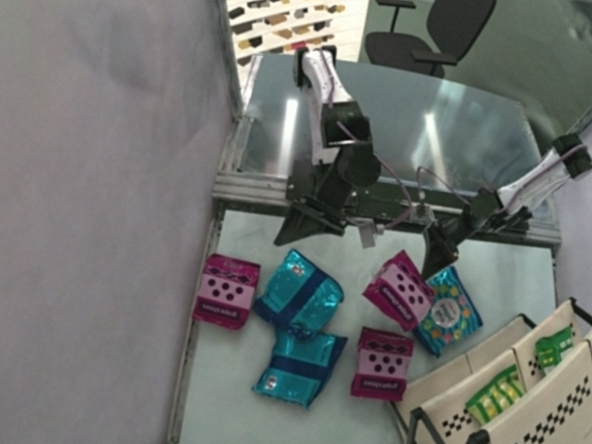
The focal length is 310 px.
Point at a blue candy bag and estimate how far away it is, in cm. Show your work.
Location: (285, 297)
Edge pixels: (278, 328), (321, 269)
Span in pixels = √((321 − 278)² + (328 − 269)²) = 73 px
Real span ≈ 17.7 cm
Distance from the camera = focal length × real span / span in pixels = 310 × 17.7 / 73 = 75.2 cm
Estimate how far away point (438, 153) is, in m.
0.888
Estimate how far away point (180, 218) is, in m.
0.659
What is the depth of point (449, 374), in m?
0.592
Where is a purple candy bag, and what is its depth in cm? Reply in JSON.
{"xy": [373, 357], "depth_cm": 60.2}
